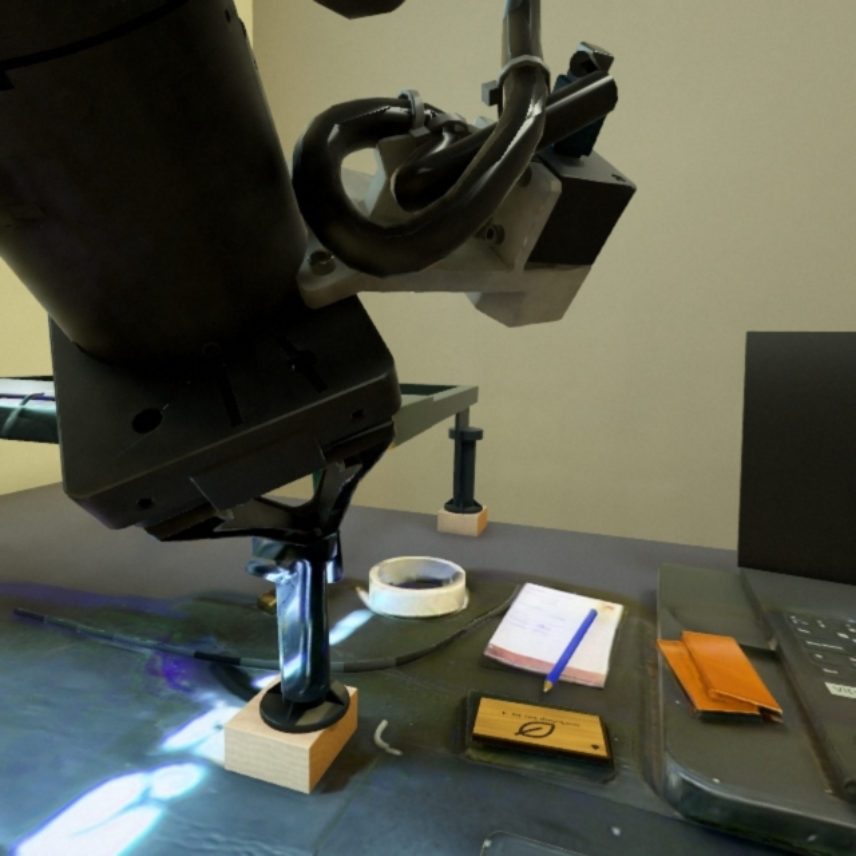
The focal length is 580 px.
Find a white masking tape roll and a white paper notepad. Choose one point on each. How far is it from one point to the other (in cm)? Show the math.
White masking tape roll: at (454, 578), depth ≈ 55.0 cm
White paper notepad: at (555, 617), depth ≈ 48.9 cm
Gap in the image plane ≈ 8.4 cm
Depth gap = 55.0 - 48.9 = 6.1 cm
Straight-line distance = sqrt(gap in the image plane^2 + depth gap^2) = sqrt(8.4^2 + 6.1^2) = 10.4 cm
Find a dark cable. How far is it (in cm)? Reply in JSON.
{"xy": [195, 656], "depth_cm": 42.3}
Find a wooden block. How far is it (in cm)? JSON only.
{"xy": [308, 764], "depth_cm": 29.7}
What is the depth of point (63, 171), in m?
0.083
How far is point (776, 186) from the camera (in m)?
1.046
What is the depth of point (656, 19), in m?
1.076
